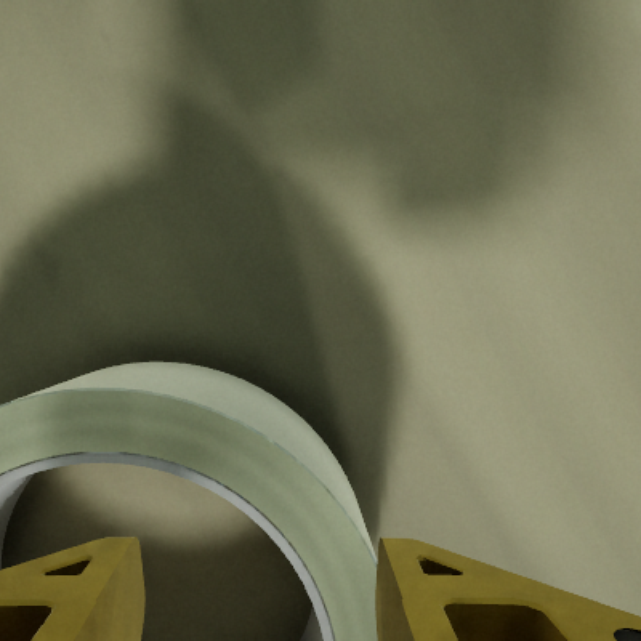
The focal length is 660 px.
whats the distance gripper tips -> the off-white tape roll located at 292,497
Approximately 0.7 inches.
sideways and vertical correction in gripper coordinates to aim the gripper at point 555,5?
Right 2.7 inches, then up 2.9 inches.
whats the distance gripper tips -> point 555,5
Approximately 5.6 inches.
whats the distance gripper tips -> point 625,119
Approximately 5.3 inches.
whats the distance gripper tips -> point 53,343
Approximately 3.5 inches.
